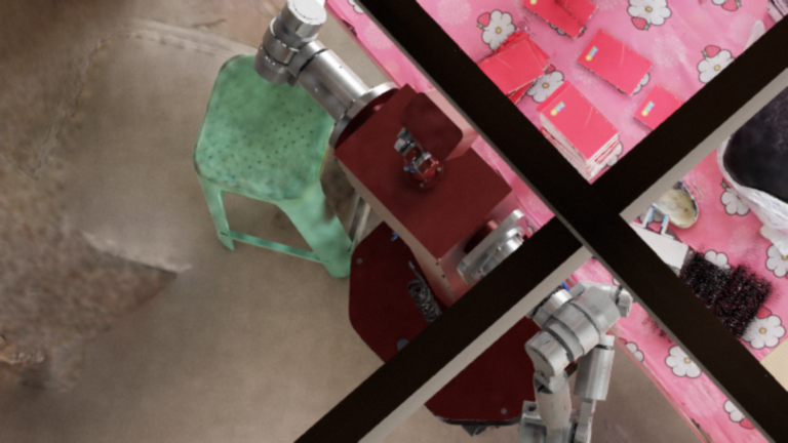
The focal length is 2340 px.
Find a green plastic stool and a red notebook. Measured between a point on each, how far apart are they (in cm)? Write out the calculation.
Green plastic stool: at (246, 116), depth ~ 491.6 cm
Red notebook: at (626, 66), depth ~ 456.1 cm
Difference in the image plane ~ 76.7 cm
Depth difference = 491.6 - 456.1 = 35.5 cm
Straight-line distance = sqrt(difference in the image plane**2 + depth difference**2) = sqrt(76.7**2 + 35.5**2) = 84.5 cm
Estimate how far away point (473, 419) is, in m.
4.972
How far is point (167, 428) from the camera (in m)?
5.374
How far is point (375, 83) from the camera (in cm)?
549.0
